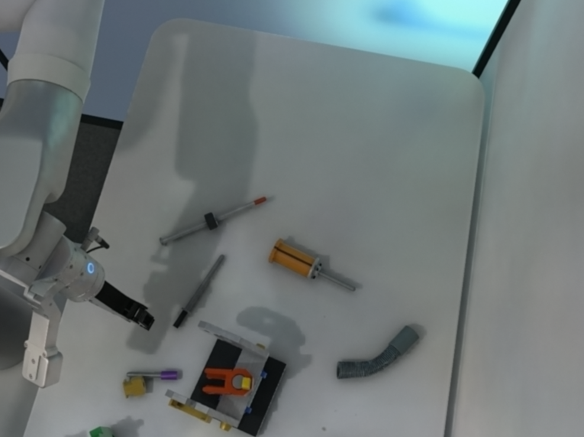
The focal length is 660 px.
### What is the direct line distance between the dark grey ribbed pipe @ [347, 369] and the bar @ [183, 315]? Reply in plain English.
Around 25.8 centimeters.

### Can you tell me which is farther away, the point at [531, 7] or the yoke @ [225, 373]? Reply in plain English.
The point at [531, 7] is further.

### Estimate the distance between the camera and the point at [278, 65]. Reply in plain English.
About 116.0 centimeters from the camera.

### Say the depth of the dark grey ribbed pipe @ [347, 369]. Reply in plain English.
97.1 centimeters, roughly.

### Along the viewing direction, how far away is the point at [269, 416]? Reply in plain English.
About 97.2 centimeters.

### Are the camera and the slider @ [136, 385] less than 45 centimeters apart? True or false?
False

